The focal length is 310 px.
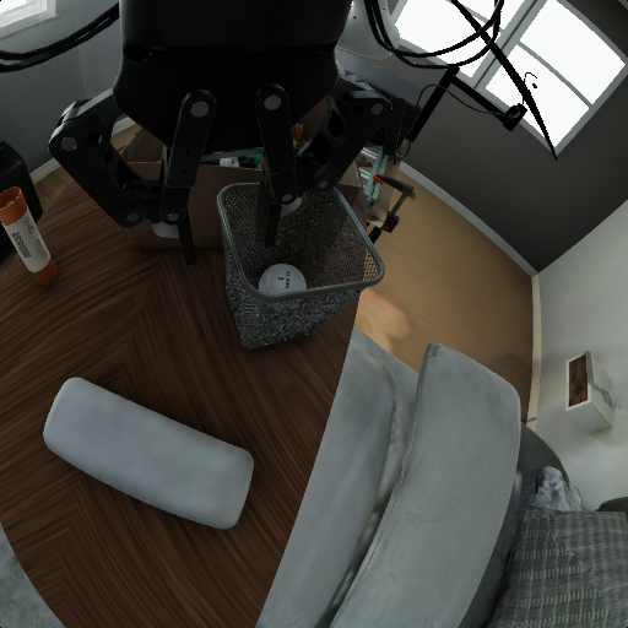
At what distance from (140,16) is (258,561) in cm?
29.2

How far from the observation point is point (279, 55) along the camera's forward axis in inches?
3.02

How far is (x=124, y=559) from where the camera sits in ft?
0.461

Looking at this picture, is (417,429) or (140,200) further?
(417,429)

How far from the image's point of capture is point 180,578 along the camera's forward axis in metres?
0.149

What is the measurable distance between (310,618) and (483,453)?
48.7 cm

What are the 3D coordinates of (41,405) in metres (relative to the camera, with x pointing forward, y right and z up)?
(0.170, -0.223, -0.075)

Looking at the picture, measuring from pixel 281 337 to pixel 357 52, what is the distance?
61.7 cm

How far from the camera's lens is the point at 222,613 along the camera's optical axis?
142 mm

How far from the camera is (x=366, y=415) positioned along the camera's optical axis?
617mm

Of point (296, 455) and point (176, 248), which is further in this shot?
point (176, 248)

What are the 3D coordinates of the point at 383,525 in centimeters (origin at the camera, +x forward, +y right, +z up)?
(46.9, 13.1, -39.9)

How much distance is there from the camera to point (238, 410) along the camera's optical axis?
0.757ft

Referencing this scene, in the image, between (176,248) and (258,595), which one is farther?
(176,248)

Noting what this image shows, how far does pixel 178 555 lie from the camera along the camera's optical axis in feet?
0.519

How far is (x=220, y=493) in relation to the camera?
16.3cm

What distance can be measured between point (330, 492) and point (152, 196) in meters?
0.571
